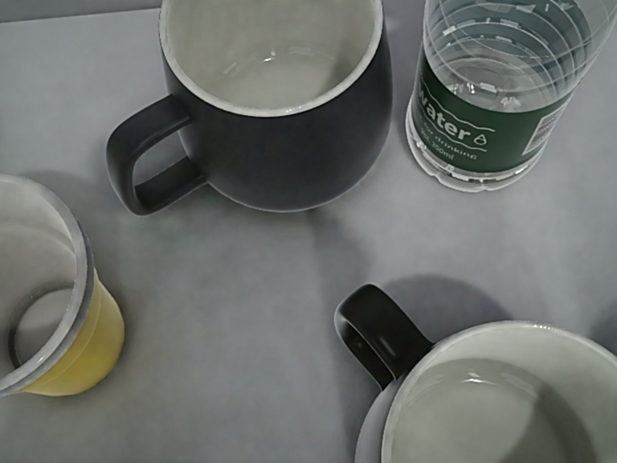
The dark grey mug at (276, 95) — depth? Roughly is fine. 34 centimeters
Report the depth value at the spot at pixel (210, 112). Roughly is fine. 25 centimeters
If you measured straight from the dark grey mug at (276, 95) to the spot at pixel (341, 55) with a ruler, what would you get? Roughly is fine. 3 centimeters
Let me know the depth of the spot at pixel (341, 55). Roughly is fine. 34 centimeters
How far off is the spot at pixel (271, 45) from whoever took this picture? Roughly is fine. 35 centimeters
